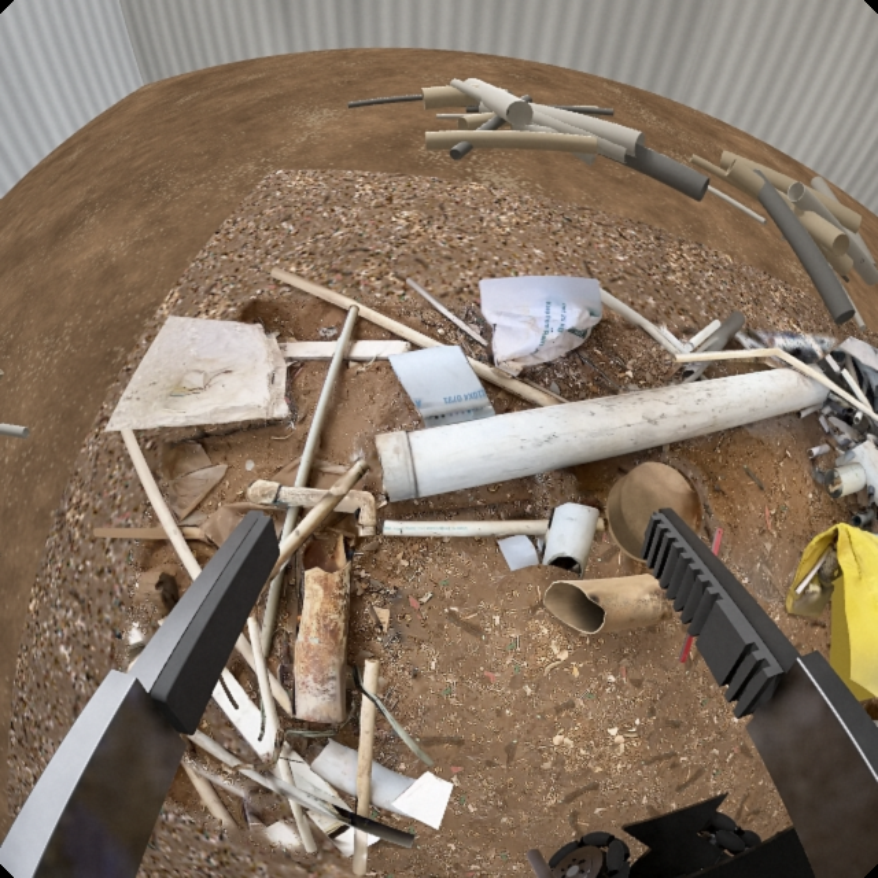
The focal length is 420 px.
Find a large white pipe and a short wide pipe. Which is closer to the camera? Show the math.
Large white pipe: pixel (679, 405), depth: about 72.3 cm
Short wide pipe: pixel (574, 546), depth: about 62.6 cm
Depths: 62.6 < 72.3
Answer: short wide pipe
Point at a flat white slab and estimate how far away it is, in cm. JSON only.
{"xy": [239, 360], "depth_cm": 81.8}
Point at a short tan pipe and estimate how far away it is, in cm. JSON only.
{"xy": [589, 612], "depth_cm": 66.2}
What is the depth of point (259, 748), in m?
0.525
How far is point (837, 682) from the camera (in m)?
0.035
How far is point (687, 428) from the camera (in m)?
0.733
